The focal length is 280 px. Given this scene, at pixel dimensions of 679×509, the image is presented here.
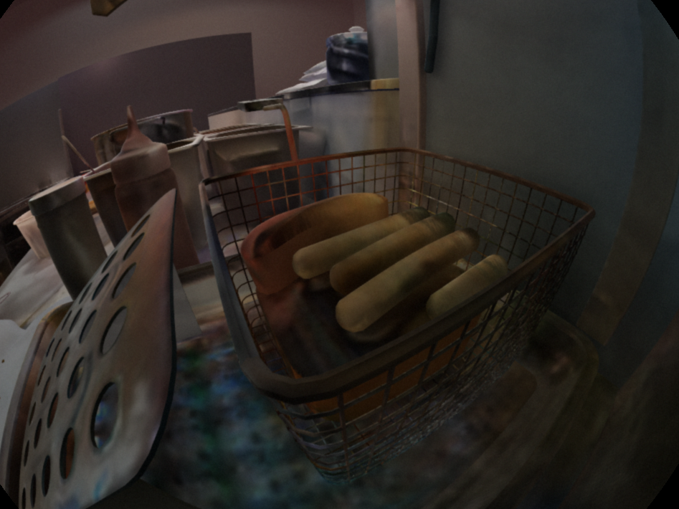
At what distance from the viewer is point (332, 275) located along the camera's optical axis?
0.476ft

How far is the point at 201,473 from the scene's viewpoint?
0.112 m

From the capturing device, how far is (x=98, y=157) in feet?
1.115

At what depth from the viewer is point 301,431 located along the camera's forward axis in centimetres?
5.5

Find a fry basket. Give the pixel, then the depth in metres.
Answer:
[394, 355], 0.045 metres

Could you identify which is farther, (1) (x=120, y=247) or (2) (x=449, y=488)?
(1) (x=120, y=247)

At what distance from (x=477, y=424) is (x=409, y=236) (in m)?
0.127

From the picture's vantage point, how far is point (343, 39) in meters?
0.282

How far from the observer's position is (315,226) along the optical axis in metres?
0.180

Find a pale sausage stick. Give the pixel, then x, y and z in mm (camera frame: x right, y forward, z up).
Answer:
(358, 307), at (8, 122, -23)

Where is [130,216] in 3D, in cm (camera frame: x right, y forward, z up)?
(-19.1, 20.4, 3.5)

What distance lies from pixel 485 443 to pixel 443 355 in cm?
6.4

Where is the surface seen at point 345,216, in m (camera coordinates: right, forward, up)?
(0.004, 0.189, 0.026)

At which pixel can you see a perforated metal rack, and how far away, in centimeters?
[133,301], 6.8 centimeters

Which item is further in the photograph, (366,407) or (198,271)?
(198,271)

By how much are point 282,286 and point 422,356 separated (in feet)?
0.296

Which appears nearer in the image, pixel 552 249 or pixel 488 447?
pixel 552 249

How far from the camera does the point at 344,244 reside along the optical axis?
165 millimetres

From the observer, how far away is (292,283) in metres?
0.173

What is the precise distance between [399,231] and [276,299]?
0.086 metres
